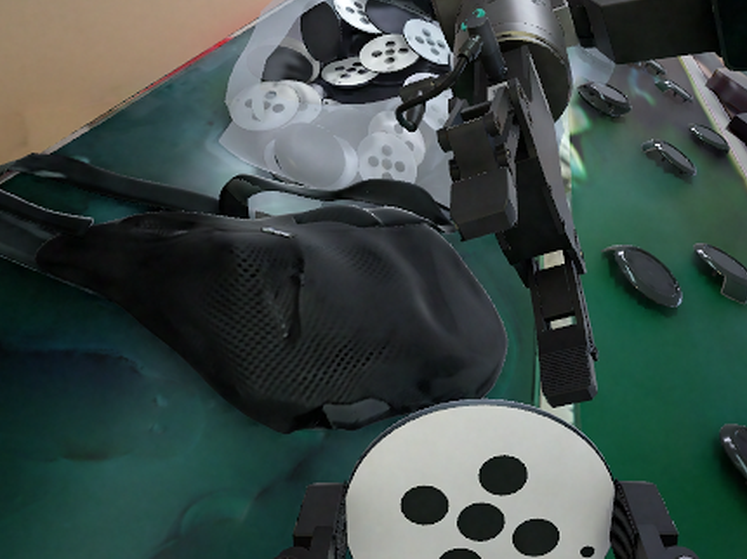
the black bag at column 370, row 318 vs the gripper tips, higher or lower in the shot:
higher
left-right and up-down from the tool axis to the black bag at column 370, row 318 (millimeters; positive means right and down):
-51, 81
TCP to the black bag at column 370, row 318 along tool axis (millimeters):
265
